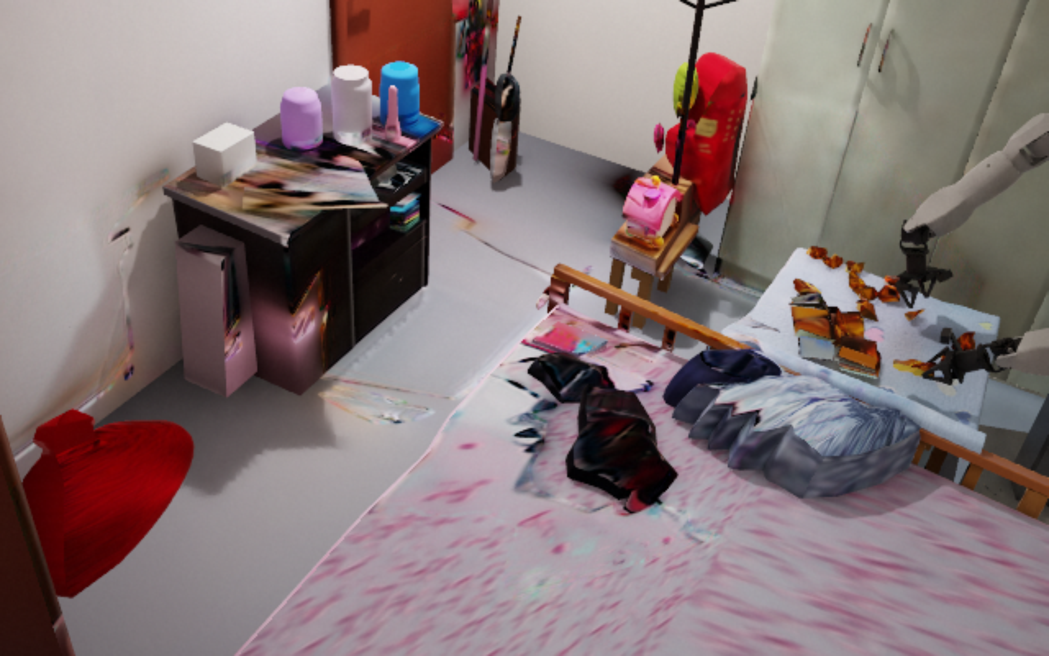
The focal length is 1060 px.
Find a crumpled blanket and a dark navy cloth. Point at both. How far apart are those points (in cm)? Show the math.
Crumpled blanket: pixel (777, 417), depth: about 269.5 cm
Dark navy cloth: pixel (685, 381), depth: about 282.7 cm
Gap in the image plane: about 22.9 cm
Depth gap = 282.7 - 269.5 = 13.2 cm
Total distance = sqrt(gap in the image plane^2 + depth gap^2) = sqrt(22.9^2 + 13.2^2) = 26.4 cm
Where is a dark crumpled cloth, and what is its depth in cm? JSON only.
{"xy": [595, 456], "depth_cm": 264.2}
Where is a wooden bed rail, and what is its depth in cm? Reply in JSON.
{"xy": [659, 315], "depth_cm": 301.6}
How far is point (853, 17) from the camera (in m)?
3.44
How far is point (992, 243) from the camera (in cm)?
361.2
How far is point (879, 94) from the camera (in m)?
3.53
